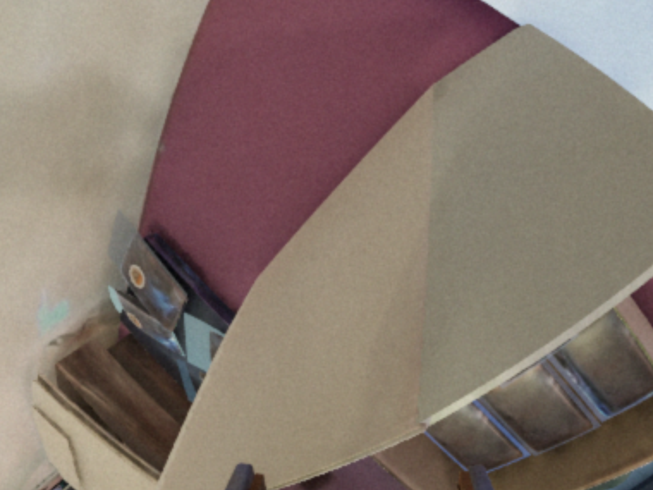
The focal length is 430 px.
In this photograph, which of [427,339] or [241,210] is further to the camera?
[241,210]

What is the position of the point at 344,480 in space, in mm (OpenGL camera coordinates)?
(22, -385, -640)

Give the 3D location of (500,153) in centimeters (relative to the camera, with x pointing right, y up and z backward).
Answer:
(6.8, 3.6, -15.8)

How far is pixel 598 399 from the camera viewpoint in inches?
14.24

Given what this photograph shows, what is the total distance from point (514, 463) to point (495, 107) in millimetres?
456

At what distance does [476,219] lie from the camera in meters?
0.140

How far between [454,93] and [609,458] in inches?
14.92

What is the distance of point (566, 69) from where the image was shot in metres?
0.160

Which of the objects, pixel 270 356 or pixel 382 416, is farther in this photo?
pixel 270 356

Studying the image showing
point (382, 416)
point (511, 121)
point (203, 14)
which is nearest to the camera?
point (382, 416)

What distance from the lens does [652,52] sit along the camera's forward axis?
22.9 centimetres

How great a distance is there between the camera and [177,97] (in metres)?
0.508

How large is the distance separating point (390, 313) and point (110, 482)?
0.718 m

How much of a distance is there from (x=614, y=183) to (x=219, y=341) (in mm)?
549

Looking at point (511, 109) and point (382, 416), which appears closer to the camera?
point (382, 416)

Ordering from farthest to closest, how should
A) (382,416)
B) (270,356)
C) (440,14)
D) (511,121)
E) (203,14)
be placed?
(203,14) → (440,14) → (270,356) → (511,121) → (382,416)

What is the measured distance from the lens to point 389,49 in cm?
36.7

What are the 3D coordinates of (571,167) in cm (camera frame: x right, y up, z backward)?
(7.3, 2.4, -11.5)

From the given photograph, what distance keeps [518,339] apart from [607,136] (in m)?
0.071

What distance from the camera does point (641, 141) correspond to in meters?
0.095

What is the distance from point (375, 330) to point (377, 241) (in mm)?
67

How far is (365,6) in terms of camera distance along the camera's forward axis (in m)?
0.362

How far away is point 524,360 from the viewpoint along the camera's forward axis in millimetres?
85
